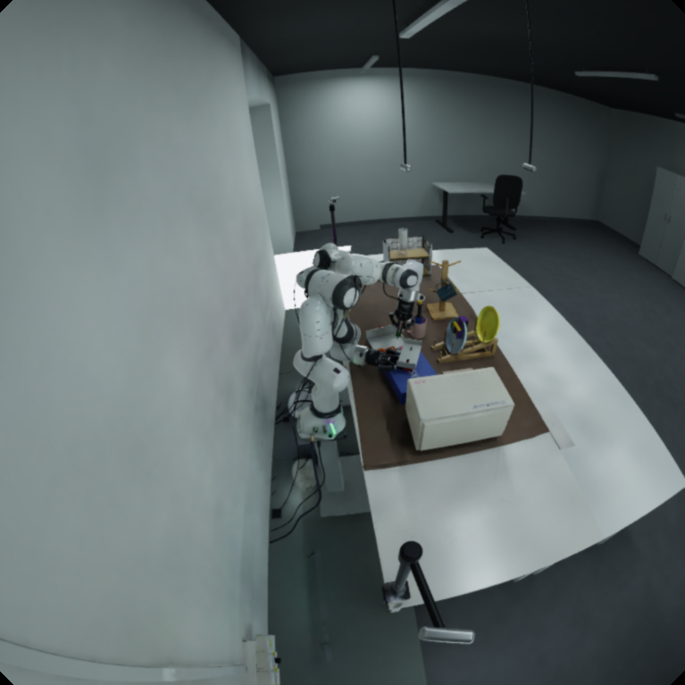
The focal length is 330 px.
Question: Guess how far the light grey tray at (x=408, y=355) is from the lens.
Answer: 143 centimetres

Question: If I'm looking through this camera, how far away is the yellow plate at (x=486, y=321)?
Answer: 152 centimetres

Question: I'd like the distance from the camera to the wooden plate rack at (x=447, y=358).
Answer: 153 centimetres

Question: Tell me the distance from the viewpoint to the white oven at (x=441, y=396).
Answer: 111 centimetres

